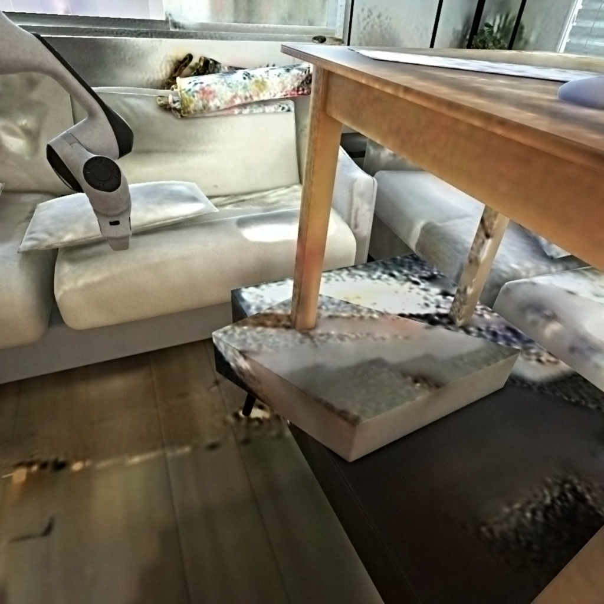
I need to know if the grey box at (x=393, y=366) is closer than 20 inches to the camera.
No
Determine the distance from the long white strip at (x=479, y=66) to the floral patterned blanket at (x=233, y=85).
Around 53.7 inches
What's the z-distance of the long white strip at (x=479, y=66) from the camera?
Around 16.8 inches
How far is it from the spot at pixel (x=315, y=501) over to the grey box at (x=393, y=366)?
Around 20.9 inches
